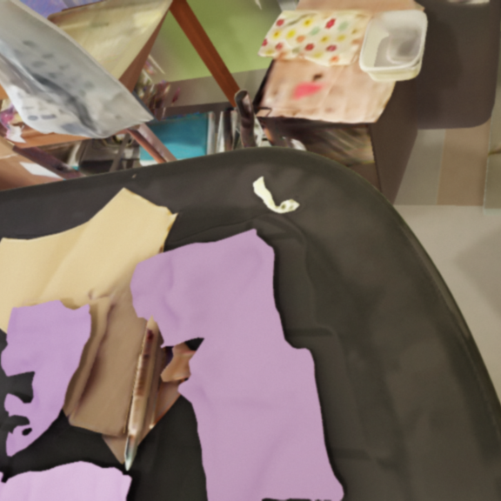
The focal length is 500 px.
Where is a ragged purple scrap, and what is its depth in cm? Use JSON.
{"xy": [54, 354], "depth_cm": 46.4}
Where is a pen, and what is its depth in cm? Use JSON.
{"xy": [135, 428], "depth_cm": 40.2}
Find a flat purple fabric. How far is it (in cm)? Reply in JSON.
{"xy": [237, 424], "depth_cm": 37.7}
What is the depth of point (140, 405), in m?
0.410
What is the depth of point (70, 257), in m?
0.520
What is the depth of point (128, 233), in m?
0.504
